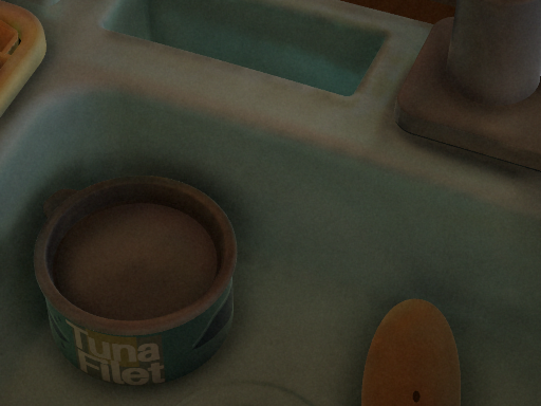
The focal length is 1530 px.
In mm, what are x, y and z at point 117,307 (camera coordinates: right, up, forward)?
(-49, -33, 486)

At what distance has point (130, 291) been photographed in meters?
0.49

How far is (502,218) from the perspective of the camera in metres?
0.47

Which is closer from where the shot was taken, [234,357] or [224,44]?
[234,357]

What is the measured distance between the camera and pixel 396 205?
1.610 feet

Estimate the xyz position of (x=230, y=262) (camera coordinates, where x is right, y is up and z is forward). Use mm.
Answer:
(-13, -19, 488)

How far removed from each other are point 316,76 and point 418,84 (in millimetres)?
63

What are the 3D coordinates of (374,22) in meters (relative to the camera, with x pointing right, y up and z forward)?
(0.036, 0.062, 0.528)

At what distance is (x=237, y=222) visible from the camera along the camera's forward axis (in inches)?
20.75

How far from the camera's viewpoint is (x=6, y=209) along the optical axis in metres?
0.50

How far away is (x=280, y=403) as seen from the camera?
495mm

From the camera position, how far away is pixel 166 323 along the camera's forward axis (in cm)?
47.3

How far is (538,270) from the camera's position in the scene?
48.3 cm

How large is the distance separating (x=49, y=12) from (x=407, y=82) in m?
0.13

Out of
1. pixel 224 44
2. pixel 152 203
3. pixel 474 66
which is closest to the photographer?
pixel 474 66

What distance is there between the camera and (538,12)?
0.47 meters

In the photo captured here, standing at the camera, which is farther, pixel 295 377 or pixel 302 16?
pixel 302 16

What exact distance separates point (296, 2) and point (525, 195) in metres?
0.12

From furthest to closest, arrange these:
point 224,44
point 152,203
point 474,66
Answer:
point 224,44 → point 152,203 → point 474,66

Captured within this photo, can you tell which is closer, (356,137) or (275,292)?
(356,137)

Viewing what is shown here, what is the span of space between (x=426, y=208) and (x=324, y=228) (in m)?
0.04

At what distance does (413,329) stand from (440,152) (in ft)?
0.19

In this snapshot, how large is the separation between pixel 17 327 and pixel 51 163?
0.06m
